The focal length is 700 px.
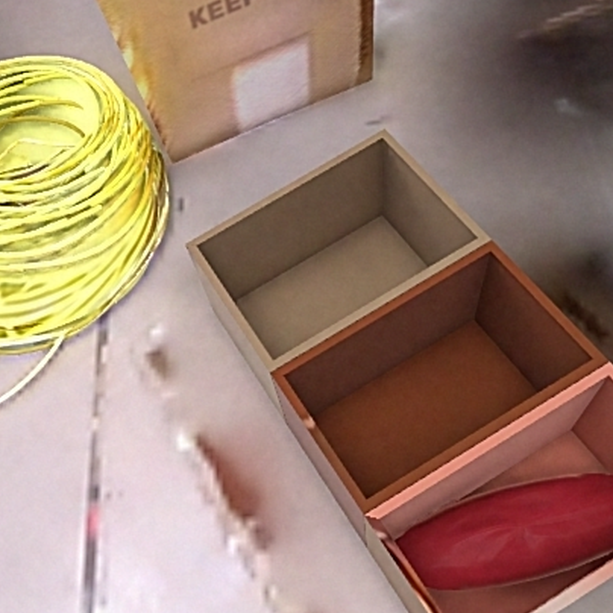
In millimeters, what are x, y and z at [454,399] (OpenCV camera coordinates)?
(107, 69, 520)

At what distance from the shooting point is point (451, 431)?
0.508 meters

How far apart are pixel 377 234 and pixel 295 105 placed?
167mm

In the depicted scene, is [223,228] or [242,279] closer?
[223,228]

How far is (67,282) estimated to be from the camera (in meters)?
0.579

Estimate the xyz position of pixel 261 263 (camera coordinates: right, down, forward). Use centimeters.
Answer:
(-3.6, -3.3, 56.0)

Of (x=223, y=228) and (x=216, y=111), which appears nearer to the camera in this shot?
(x=223, y=228)

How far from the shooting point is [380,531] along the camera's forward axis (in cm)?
38.8

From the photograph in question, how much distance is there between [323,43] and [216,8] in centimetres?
11.3

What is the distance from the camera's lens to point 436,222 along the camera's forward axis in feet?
1.712

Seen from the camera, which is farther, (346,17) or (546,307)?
(346,17)

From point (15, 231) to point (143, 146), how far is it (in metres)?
0.130

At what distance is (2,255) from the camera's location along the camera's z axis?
56.5 centimetres

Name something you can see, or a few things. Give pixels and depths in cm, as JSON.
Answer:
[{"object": "three-compartment open box", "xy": [452, 414], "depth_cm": 51.4}, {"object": "yellow wire coil", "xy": [9, 255], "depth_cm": 56.4}]

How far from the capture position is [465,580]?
0.427 metres

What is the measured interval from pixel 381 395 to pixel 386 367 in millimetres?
21

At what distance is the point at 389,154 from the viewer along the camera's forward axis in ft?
1.749

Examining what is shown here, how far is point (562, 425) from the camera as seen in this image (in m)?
0.471
